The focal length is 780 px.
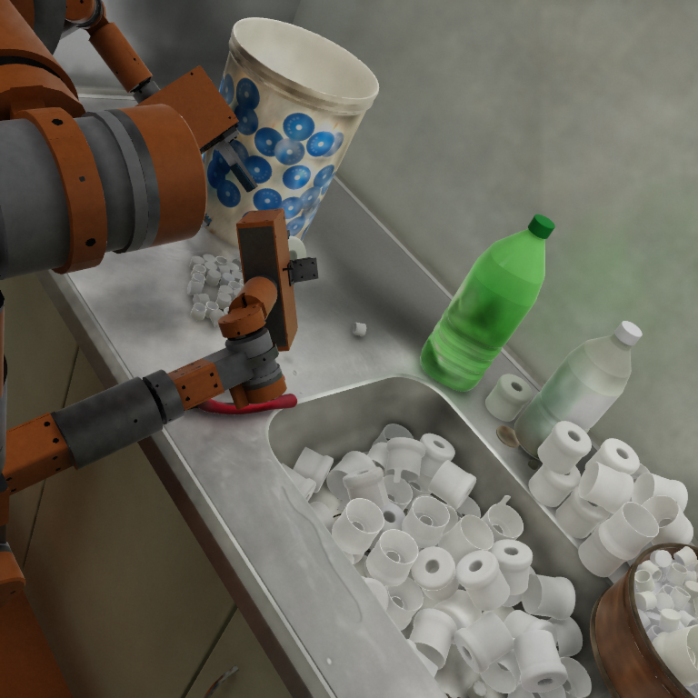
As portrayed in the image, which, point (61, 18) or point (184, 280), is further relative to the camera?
point (184, 280)

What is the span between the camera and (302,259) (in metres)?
0.987

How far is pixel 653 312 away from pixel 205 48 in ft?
3.287

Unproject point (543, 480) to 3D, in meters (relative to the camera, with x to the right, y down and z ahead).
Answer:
(0.275, 0.186, 1.101)

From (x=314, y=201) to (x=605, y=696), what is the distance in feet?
2.712

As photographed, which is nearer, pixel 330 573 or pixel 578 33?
pixel 330 573

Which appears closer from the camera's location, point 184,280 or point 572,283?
point 184,280

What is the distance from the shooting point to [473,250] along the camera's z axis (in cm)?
140.2

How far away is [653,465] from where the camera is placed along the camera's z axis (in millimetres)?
1223

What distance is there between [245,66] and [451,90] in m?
0.427

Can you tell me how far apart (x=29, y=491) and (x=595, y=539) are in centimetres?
104.0

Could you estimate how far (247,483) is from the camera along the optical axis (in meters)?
0.927

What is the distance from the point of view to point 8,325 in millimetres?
1412

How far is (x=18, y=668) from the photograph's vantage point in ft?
4.363

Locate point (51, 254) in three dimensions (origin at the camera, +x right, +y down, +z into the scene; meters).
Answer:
(-0.143, -0.046, 0.373)

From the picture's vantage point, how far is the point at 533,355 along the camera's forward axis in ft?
4.423

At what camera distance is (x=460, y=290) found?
3.809 feet

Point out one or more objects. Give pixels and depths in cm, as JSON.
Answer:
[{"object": "white hollow cylinder", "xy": [427, 513], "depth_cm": 110.5}, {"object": "translucent bottle", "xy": [608, 374], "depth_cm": 106.9}, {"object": "green bottle", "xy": [483, 331], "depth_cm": 114.6}]
